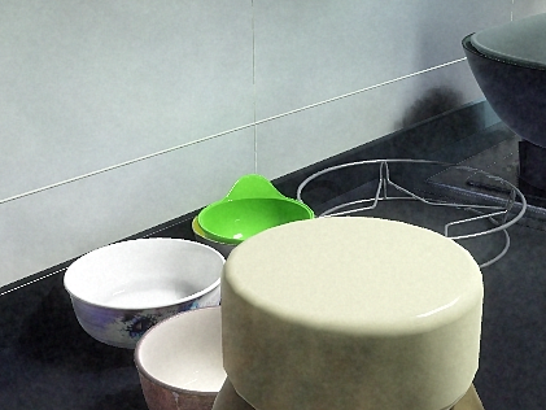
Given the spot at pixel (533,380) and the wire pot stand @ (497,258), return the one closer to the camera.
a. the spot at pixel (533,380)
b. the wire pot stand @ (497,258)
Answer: a.
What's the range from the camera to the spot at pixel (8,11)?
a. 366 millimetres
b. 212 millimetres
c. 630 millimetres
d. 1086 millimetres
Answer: c.
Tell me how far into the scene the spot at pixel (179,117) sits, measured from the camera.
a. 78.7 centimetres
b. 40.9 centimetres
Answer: a.
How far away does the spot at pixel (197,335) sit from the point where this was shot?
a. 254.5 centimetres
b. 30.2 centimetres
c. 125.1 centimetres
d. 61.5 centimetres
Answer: d.
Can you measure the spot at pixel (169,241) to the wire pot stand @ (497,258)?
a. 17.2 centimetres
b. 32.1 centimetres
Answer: b.
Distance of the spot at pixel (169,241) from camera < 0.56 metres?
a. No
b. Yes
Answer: a.
